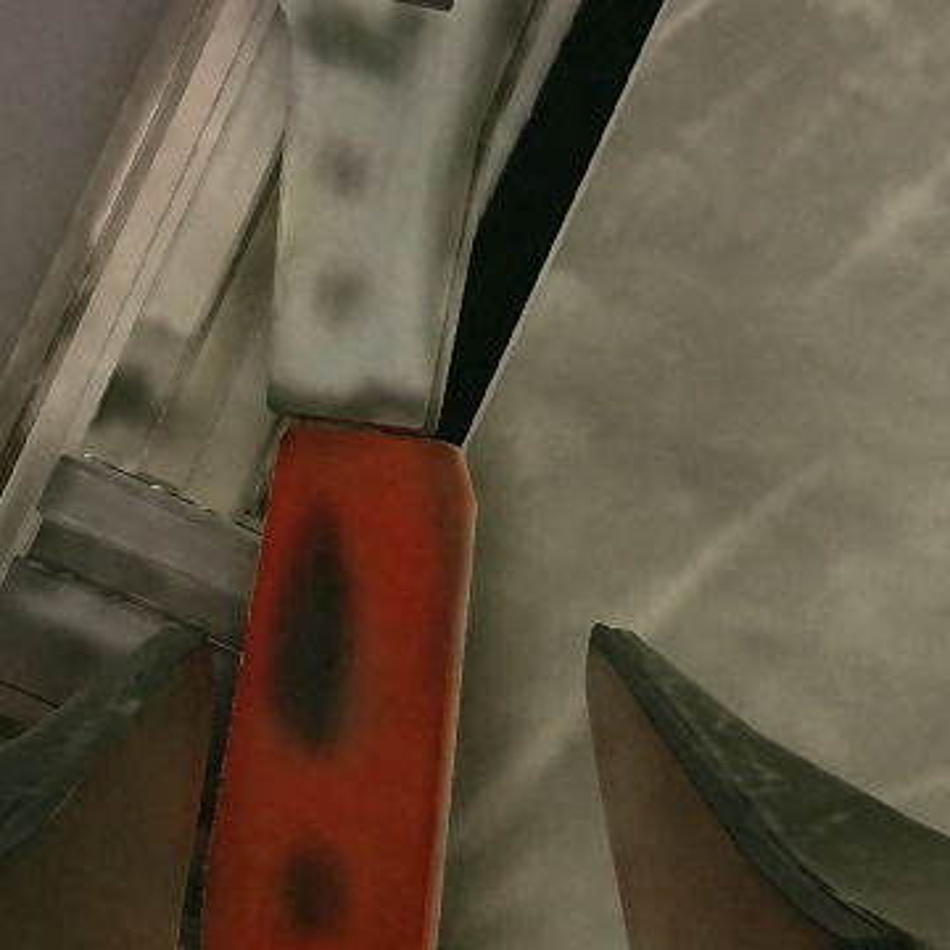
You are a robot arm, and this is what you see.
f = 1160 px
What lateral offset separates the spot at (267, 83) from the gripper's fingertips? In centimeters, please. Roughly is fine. Left 2 centimetres
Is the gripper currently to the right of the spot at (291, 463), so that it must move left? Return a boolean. True
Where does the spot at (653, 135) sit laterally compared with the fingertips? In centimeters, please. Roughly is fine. Right 4 centimetres
